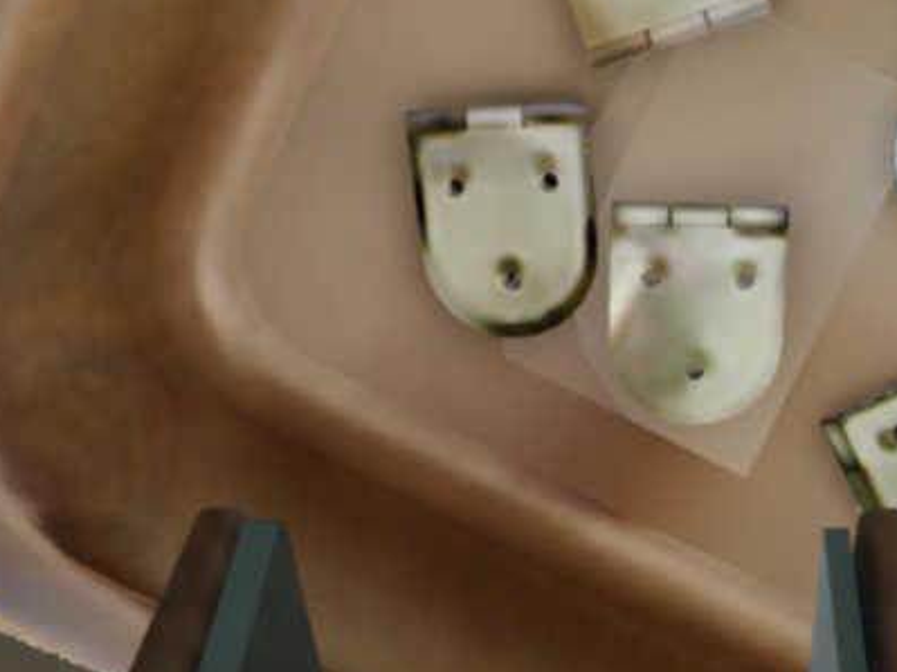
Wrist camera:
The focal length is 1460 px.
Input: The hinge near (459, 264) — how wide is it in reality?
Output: ~0.033 m
